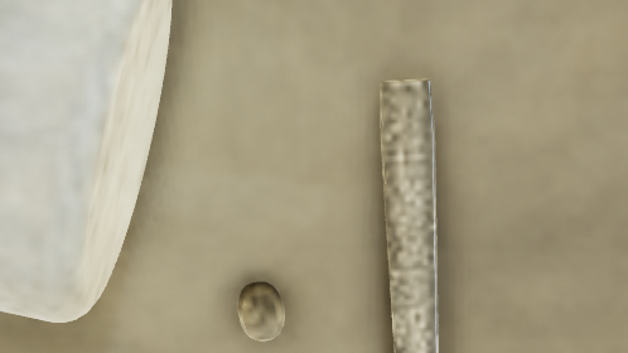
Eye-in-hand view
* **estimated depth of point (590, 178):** 15.6 cm.
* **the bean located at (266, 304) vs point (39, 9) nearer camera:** Point (39, 9).
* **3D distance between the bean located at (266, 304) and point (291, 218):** 1.5 cm.
